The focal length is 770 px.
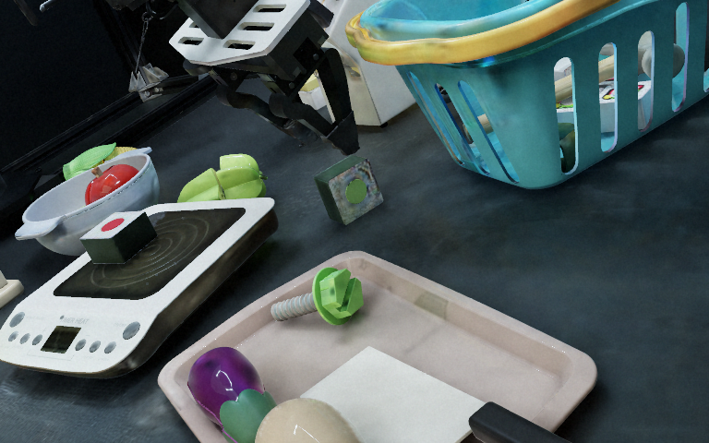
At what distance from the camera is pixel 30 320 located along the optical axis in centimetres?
52.9

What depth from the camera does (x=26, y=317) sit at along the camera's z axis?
0.54m

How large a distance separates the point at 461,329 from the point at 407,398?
0.06m

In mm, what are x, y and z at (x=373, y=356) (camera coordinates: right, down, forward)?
(10, 70, 394)

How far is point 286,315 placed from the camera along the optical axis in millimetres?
457

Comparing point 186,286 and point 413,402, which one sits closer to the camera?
point 413,402

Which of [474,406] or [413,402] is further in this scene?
[413,402]

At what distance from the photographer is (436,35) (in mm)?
442

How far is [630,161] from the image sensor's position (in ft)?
1.64

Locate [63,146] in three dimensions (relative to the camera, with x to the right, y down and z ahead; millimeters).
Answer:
(-416, -107, 1095)

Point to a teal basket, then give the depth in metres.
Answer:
(438, 44), 0.425 metres

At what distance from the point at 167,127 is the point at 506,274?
2.201 feet

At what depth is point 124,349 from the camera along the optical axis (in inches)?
17.93

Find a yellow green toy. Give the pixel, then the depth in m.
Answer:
[233, 174], 0.622 m

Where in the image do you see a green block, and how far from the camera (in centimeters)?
(349, 182), 55.5 centimeters

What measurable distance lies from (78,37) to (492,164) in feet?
2.76

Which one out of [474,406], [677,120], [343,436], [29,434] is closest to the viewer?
[343,436]

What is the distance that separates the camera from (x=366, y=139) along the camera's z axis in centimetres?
70.6

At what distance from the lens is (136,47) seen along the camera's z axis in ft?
3.91

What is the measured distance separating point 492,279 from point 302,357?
0.12 m
